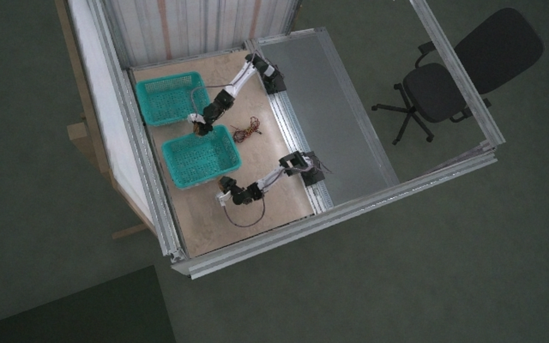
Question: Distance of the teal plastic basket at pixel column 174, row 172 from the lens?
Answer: 5.5 ft

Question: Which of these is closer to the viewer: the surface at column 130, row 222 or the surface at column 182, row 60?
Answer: The surface at column 182, row 60

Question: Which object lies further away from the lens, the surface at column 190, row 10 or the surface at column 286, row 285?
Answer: The surface at column 286, row 285

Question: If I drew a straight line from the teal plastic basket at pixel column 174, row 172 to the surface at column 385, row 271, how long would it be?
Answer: 6.1 ft

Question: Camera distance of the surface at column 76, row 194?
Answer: 7.8 ft

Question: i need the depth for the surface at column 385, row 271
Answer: 8.8 ft

